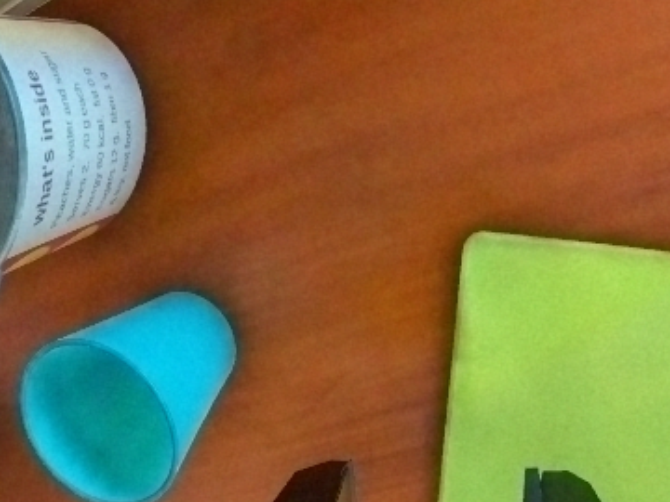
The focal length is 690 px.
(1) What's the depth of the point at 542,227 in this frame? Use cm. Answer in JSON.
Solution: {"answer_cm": 16.3}
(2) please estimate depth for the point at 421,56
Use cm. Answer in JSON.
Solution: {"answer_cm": 16.0}
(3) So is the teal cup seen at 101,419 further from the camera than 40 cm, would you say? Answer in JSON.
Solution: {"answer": false}
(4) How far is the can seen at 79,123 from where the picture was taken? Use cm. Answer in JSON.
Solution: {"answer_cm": 14.8}
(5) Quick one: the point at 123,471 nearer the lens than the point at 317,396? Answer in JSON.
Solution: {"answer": true}
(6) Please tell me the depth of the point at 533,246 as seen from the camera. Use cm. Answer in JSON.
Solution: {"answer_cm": 15.9}
